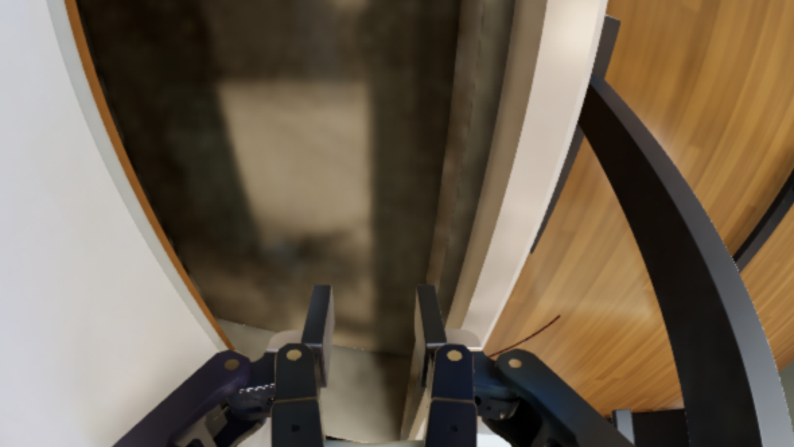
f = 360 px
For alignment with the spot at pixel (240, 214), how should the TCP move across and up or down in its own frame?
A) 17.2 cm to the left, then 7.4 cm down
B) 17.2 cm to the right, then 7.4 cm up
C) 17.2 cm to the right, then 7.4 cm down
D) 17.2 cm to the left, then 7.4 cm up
A
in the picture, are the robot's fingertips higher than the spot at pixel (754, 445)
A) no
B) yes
B
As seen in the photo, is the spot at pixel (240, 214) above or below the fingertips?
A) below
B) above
B
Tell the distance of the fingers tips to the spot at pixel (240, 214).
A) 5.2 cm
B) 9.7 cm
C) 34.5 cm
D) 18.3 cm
C
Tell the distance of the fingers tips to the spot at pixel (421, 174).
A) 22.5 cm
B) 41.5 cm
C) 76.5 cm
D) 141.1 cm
A
